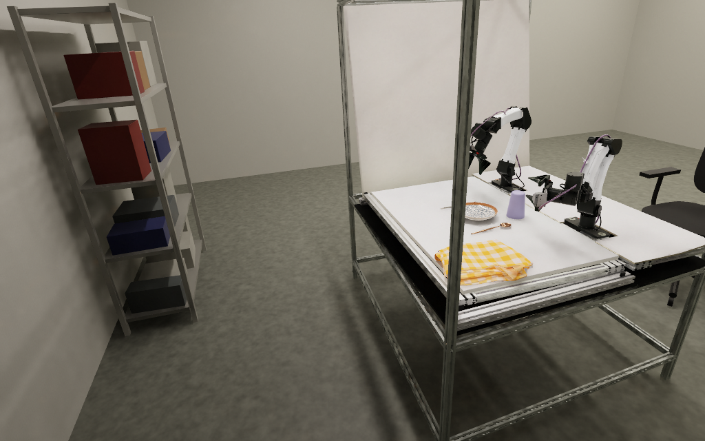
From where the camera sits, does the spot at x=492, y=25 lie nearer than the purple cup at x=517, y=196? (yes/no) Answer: No.
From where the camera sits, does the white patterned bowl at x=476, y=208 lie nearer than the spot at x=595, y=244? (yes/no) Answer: No.
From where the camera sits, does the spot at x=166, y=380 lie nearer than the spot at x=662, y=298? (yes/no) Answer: Yes.
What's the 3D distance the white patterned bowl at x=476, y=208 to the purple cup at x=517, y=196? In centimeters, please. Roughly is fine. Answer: About 21 cm.
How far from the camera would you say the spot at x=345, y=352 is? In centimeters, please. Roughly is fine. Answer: About 226 cm.
